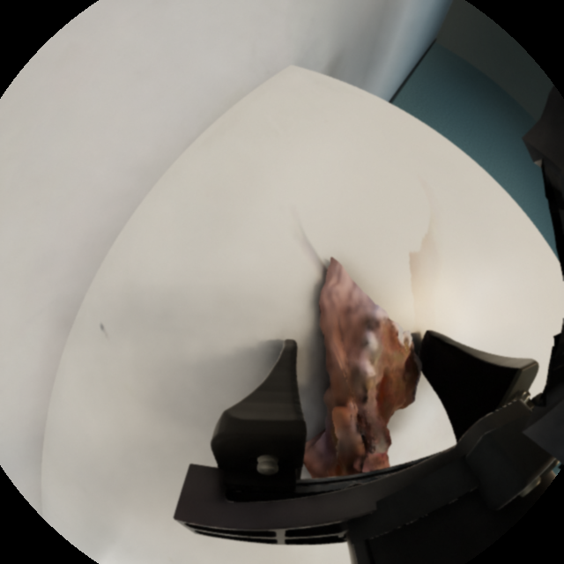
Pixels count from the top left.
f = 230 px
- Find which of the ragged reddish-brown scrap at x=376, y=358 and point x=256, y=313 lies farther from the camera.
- My answer is point x=256, y=313.
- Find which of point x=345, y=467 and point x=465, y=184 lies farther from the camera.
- My answer is point x=465, y=184.
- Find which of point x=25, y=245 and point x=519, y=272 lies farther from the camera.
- My answer is point x=519, y=272.
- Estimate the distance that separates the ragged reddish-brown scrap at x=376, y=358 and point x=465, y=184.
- Roughly 172 millimetres.
